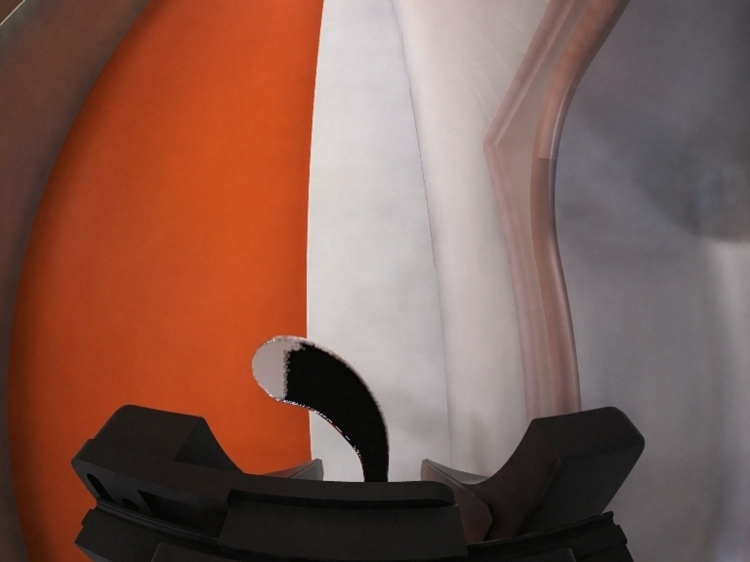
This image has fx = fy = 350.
Compute the x-y correction (end-effector frame, no approach) needed to point the gripper at point (476,272).
=> right: 5.6 cm, up: 7.4 cm
How far is it, along the gripper's heading, from the fingertips to point (443,217)?
=> 13.4 cm
Give the along-axis distance from the fingertip plane to point (476,272).
=> 6.5 cm
Quick one: gripper-relative move to point (192,275), all three components?
=> left: 15.7 cm, up: 4.2 cm, forward: 15.2 cm
Point (443,217) is the target. How far do I shift sideways and vertically to align?
=> right: 5.1 cm, up: 9.2 cm
